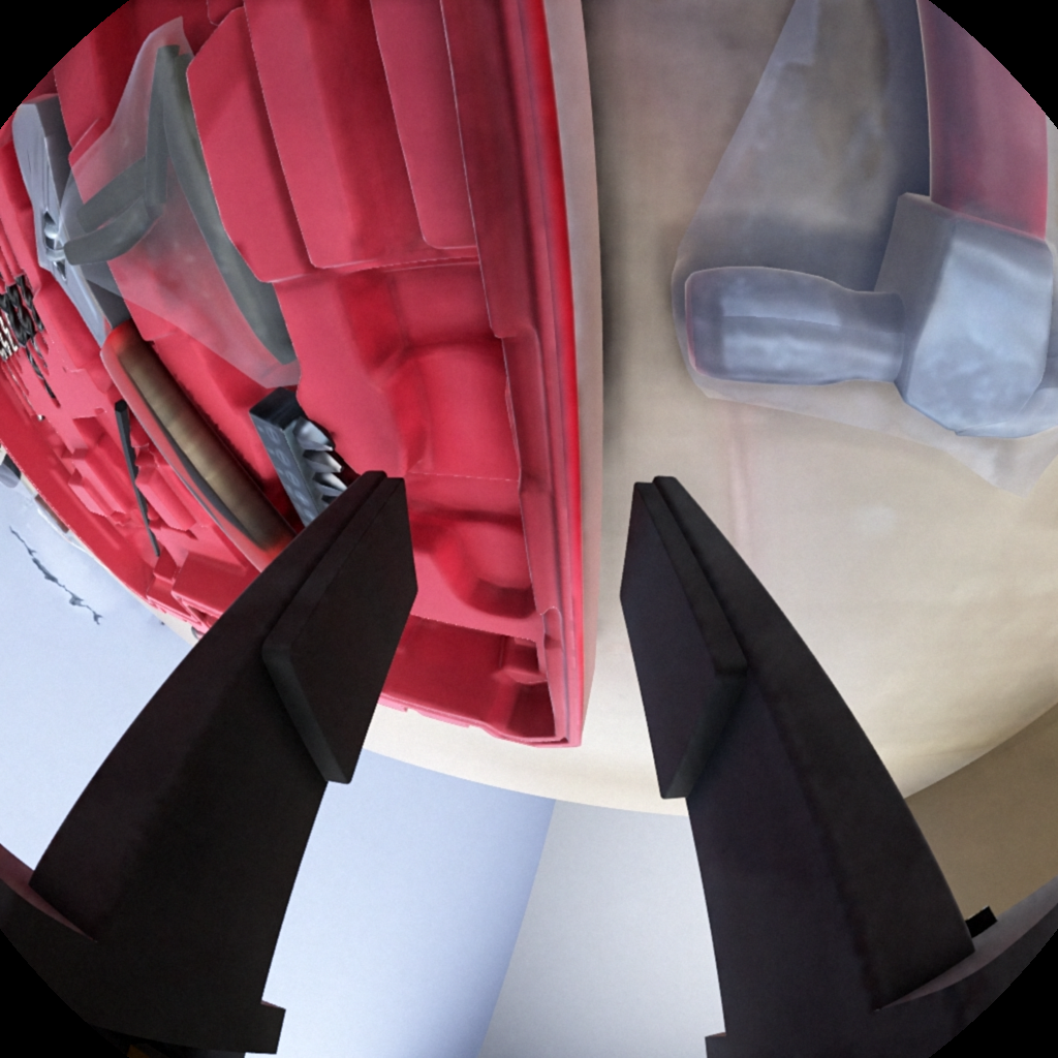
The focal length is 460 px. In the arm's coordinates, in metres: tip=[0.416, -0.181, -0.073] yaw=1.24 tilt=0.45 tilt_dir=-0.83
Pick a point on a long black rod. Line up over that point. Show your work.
Long black rod: at (130, 454)
Spot straight below the gripper: (538, 480)
Offset right in the image ≈ -0.154 m
Offset up in the image ≈ -0.017 m (measured parallel to the ground, though from here the point appears above the landing spot)
Image right, in the arm's axes = (cos(yaw), sin(yaw)) = (cos(1.24), sin(1.24)) = (0.325, 0.946)
Image up, in the arm's axes = (-sin(yaw), cos(yaw)) = (-0.946, 0.325)
Move = offset right × image right + offset up × image up = -0.154 × (0.325, 0.946) + (-0.017) × (-0.946, 0.325) = (-0.034, -0.151) m
Target = tip + move = (0.416, -0.181) + (-0.034, -0.151) = (0.382, -0.332) m
Length of the move = √((-0.034)² + (-0.151)²) = 0.155 m
Already lined up (within 0.02 m)? 0.155 ≥ 0.02, so no
